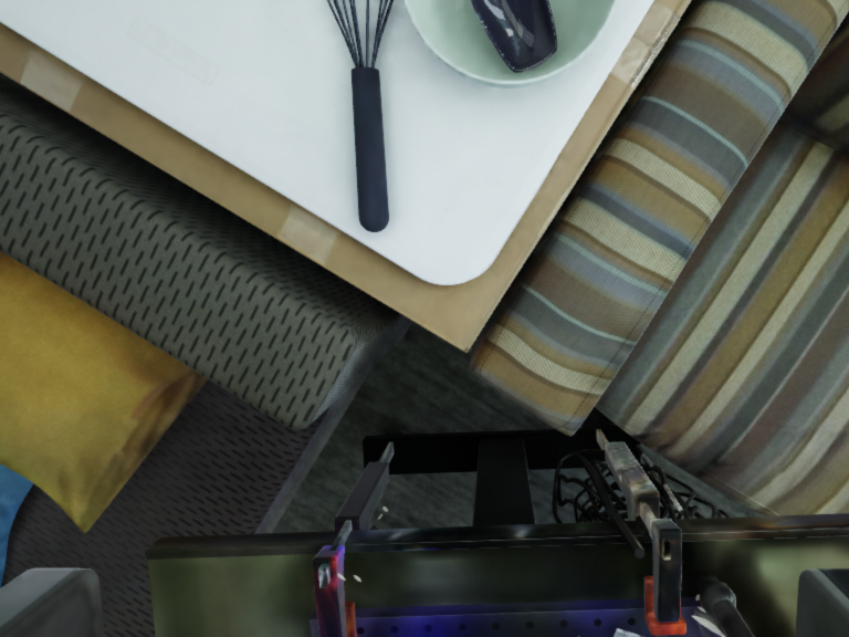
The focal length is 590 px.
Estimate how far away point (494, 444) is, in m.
1.073
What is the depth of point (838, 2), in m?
0.517
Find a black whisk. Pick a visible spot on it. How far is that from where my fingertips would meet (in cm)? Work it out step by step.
Where the fingertips would meet: pixel (455, 598), depth ≈ 7.8 cm
Black whisk: pixel (368, 101), depth ≈ 44.7 cm
Ahead = object depth - fingertip depth = 44.7 - 7.8 = 36.9 cm
Right of the fingertips ≈ -9.1 cm
Down from the fingertips ≈ -20.1 cm
Straight-line distance = √(ahead² + right² + down²) = √(36.9² + (-9.1)² + (-20.1)²) = 43.0 cm
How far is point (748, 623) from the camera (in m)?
0.456
